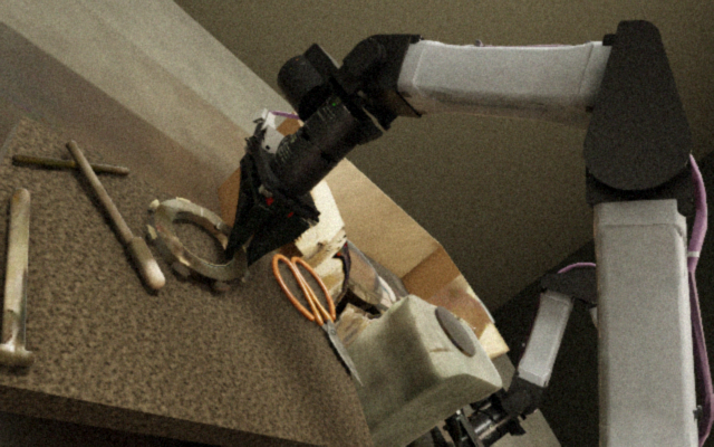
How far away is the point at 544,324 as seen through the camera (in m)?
0.908

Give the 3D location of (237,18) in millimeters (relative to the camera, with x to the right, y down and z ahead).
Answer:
(-490, -836, 1923)

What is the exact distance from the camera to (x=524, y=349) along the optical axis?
3.064 ft

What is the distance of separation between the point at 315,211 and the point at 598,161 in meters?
0.292

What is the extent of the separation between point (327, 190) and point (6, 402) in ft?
1.801

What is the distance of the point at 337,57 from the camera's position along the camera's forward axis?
6.972 ft

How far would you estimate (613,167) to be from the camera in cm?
31.8

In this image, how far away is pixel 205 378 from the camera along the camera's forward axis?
38.9 centimetres

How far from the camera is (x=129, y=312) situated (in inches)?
14.73

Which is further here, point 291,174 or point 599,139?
point 291,174

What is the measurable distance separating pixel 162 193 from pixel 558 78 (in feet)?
1.348

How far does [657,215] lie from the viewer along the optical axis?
0.309m

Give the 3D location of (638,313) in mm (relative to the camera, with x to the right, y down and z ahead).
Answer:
(184, 59, 308)

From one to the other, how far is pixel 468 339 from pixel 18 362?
598 millimetres

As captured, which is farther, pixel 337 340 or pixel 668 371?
pixel 337 340

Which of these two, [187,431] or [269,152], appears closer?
[187,431]

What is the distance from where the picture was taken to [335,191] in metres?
1.153
